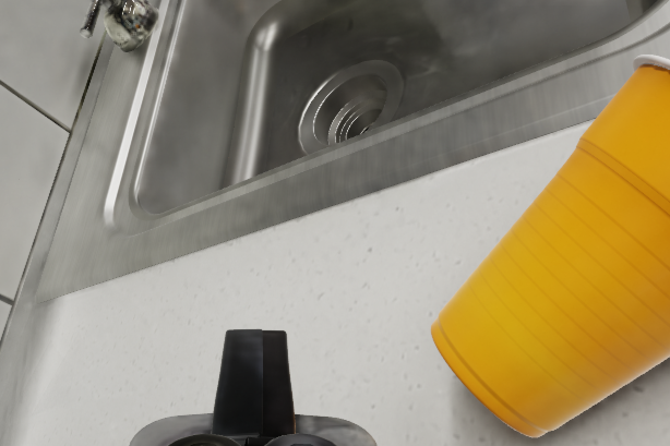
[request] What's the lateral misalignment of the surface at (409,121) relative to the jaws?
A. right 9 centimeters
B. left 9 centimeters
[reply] A
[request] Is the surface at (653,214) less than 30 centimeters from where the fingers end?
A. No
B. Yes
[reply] B
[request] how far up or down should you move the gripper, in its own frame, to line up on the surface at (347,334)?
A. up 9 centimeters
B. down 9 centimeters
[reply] B
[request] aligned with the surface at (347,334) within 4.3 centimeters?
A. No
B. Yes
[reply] A
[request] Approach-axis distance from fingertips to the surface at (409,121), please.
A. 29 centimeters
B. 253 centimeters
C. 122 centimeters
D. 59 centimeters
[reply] A
